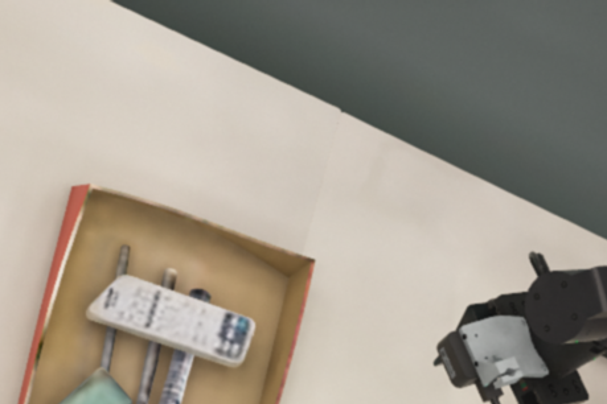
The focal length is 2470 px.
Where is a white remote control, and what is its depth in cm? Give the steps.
Pixel: (180, 324)
Endpoints: (100, 294), (249, 345)
Size in the image = √((249 − 100)² + (345 − 294)²) = 157 px
True size ≈ 14.3 cm
Distance from the camera = focal length × true size / size in the image = 2470 × 14.3 / 157 = 225.0 cm
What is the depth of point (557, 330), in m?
1.901
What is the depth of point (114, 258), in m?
2.285
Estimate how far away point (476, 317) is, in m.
2.021
